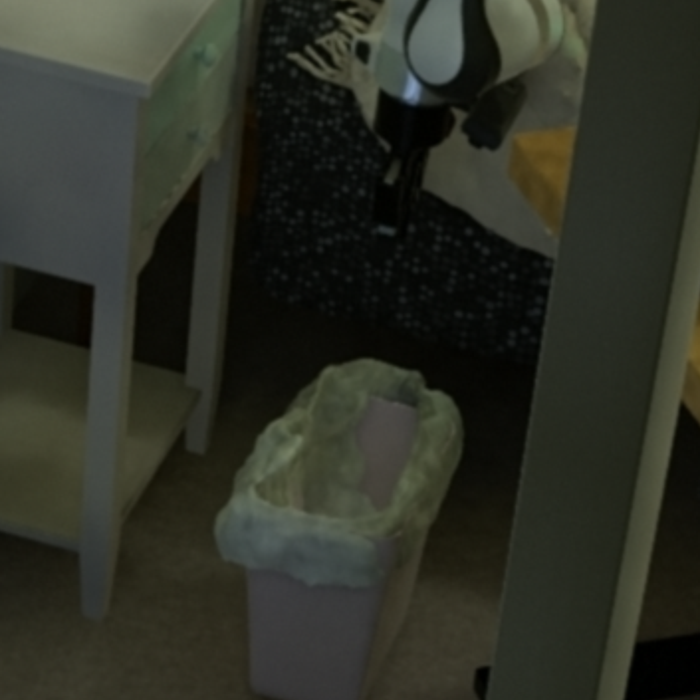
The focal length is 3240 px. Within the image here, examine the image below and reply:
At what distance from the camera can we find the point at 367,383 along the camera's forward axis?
11.278 ft

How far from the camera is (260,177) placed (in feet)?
11.49

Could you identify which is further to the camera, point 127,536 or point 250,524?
point 127,536

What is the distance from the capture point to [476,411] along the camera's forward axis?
3906 millimetres

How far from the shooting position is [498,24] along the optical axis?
3.06 metres

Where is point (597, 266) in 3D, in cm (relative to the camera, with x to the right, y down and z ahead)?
(12.2, -4.1, 159.8)

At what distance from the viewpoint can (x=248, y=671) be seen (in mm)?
3470

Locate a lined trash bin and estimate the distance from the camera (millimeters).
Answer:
[383,474], 3476 millimeters

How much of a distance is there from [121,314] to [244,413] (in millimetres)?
598

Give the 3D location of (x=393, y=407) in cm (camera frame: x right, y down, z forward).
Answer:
(4.6, 6.1, 343.5)

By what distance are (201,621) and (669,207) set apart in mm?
2022

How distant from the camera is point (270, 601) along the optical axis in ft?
10.96

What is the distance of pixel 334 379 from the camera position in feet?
11.26

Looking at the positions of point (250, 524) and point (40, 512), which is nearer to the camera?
point (250, 524)

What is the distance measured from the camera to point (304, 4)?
11.185 ft

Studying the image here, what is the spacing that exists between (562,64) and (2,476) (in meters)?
0.78

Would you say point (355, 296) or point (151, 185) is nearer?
point (151, 185)

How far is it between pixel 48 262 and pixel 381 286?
0.41 m
